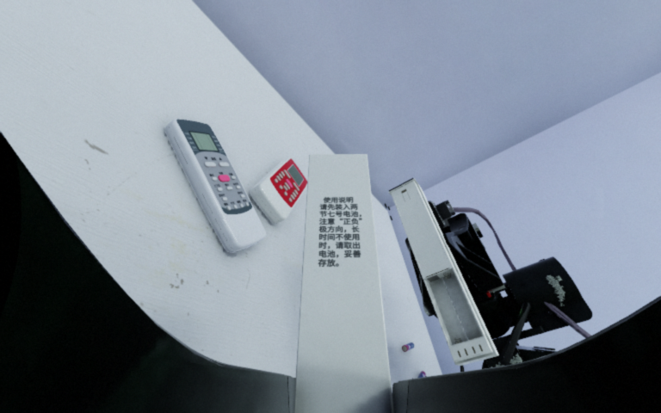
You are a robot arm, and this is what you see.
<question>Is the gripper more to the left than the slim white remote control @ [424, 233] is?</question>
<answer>yep</answer>
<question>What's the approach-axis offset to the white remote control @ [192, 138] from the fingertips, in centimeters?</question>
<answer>20.8 cm</answer>
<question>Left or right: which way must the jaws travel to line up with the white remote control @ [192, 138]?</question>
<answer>left</answer>
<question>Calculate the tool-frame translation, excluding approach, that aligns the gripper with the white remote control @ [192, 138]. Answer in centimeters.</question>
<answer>left: 13.1 cm; up: 7.4 cm</answer>
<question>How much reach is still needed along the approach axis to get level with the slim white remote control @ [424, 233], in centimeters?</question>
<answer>16.1 cm</answer>
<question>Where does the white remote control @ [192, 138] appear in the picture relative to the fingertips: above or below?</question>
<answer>above</answer>
